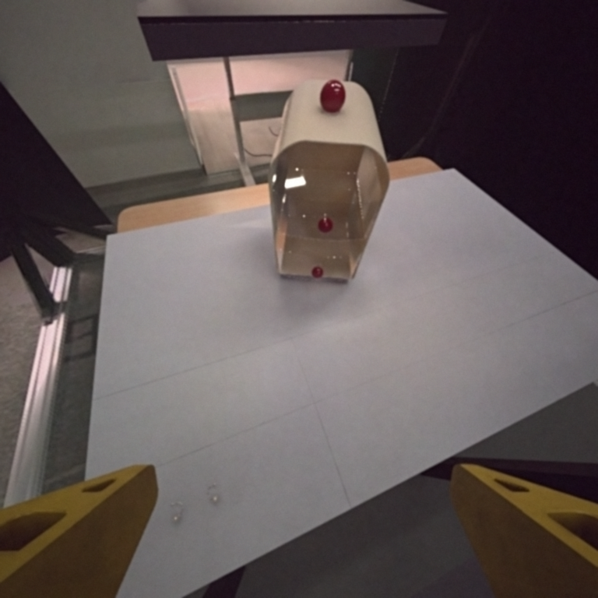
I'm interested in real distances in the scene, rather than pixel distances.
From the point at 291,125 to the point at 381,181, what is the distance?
110mm

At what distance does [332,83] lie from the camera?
0.217 m

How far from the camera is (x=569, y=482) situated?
1.145 ft

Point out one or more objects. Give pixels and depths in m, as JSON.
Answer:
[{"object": "cream dome topped box", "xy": [318, 143], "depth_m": 0.338}]

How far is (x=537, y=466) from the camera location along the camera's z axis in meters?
0.406

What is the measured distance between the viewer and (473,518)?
6.6 centimetres

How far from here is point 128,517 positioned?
0.063 meters

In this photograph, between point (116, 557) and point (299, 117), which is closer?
point (116, 557)

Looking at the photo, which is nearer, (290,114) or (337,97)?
(337,97)

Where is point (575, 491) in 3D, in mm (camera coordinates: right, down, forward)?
(409, 284, 344)

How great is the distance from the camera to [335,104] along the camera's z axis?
0.736 feet

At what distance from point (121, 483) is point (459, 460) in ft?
2.594

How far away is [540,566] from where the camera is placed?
48 mm

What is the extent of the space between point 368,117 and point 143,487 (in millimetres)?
322

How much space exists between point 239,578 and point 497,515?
0.826 meters

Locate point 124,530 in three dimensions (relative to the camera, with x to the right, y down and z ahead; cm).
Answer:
(-4.6, 6.1, 6.1)

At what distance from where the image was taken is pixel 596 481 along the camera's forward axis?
1.043 ft

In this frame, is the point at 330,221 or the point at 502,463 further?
the point at 502,463
